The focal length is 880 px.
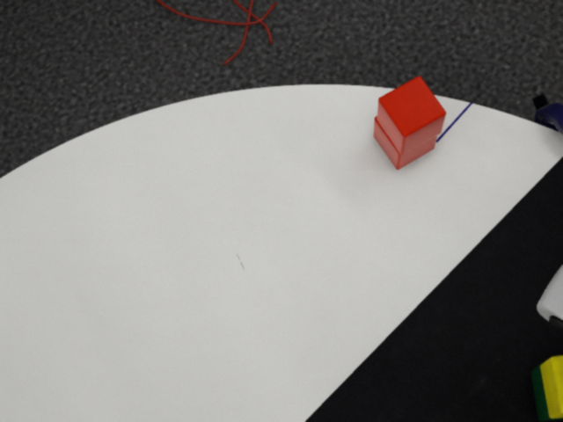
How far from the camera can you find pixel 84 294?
3.022 ft

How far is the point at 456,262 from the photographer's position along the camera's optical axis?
35.59 inches

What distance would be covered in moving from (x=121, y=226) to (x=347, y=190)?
246mm

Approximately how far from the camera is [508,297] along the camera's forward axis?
0.887 meters

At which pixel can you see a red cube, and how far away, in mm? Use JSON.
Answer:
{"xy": [407, 111], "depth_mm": 855}

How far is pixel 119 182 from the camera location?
0.960 m

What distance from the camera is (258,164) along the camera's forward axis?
0.955m

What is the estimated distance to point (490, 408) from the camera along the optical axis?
2.799ft

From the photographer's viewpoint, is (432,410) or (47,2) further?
(47,2)

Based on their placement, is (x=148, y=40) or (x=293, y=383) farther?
(x=148, y=40)

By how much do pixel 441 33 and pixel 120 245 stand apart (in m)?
1.126

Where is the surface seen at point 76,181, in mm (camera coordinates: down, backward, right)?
(-32, -964, -226)

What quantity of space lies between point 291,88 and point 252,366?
31.2 centimetres

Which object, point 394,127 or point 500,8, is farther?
point 500,8

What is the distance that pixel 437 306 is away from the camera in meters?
0.889

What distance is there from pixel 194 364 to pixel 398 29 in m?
1.164

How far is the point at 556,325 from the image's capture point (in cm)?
60.6

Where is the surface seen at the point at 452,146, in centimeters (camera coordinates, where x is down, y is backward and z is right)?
(-7.0, -94.5, 18.4)
